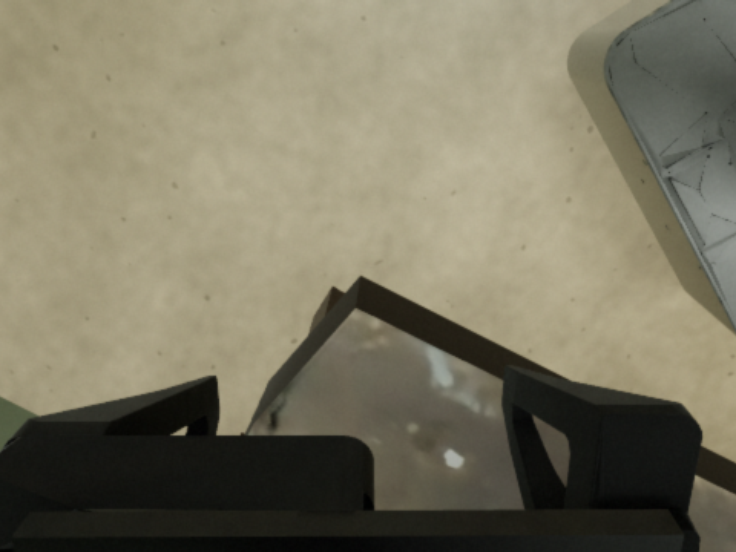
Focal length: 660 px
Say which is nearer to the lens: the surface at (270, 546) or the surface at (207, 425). the surface at (270, 546)
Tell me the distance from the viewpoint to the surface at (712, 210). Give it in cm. 87 centimeters
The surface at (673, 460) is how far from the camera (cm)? 13 centimeters
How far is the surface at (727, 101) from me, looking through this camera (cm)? 83 centimeters
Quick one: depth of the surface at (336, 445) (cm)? 12 centimeters
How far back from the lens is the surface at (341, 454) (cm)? 12 centimeters
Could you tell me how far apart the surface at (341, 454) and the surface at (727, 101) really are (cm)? 88 centimeters
